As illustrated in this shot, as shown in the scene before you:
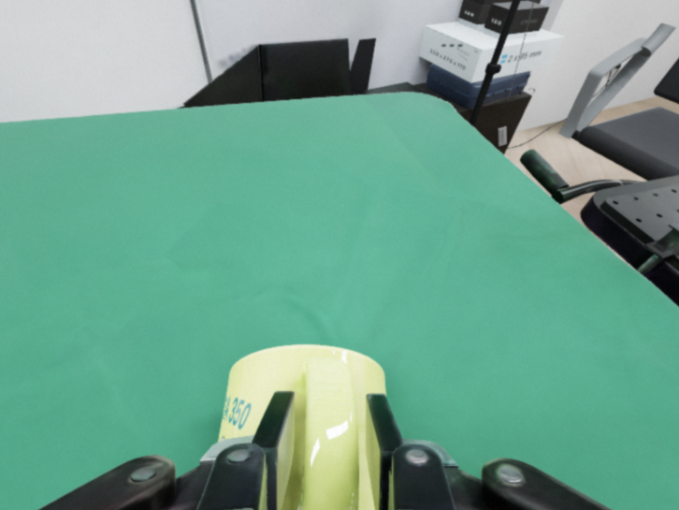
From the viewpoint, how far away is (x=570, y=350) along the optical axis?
10.00 inches

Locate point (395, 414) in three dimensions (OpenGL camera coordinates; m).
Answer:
(0.036, -0.103, -0.217)

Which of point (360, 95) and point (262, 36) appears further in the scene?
point (262, 36)

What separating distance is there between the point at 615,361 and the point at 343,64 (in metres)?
1.278

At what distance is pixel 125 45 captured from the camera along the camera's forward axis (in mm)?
974

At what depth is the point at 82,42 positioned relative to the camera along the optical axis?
3.038 ft

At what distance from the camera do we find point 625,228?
14.49 inches

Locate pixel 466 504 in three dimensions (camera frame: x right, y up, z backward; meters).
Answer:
(0.026, -0.052, -0.070)

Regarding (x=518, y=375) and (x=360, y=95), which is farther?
(x=360, y=95)

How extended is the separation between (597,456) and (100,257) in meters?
0.397

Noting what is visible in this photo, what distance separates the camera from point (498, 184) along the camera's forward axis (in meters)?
0.401

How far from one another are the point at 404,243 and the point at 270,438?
257mm

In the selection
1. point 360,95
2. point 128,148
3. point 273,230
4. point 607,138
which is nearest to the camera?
point 273,230

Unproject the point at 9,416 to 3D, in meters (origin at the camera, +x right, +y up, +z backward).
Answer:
(-0.204, -0.100, -0.202)

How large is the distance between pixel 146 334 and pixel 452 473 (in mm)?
237

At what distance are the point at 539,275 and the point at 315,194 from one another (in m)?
0.233

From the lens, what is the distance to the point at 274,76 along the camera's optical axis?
3.833ft

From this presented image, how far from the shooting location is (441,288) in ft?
0.948

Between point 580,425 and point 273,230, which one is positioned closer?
point 580,425

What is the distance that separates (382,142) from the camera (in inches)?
17.69

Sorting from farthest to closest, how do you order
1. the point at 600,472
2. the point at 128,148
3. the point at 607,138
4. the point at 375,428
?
1. the point at 607,138
2. the point at 128,148
3. the point at 600,472
4. the point at 375,428

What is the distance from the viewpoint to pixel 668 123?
3.862 feet

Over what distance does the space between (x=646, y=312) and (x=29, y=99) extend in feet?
4.726
